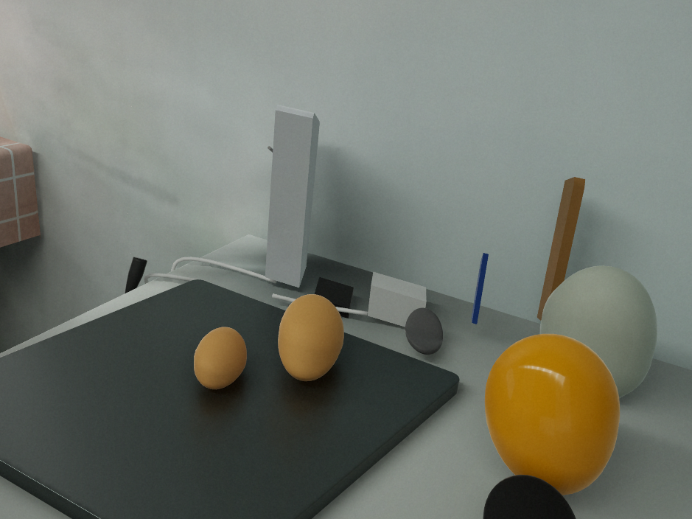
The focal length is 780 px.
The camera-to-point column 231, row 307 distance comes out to 24 inches.
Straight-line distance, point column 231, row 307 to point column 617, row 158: 12 inches.
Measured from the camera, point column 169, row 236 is 33 inches away.
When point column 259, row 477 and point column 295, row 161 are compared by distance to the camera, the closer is point column 259, row 477.
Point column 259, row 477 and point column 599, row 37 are 15 inches apart.
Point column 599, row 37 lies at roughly 22 inches from the camera.
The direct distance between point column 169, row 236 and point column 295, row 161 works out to 11 inches.
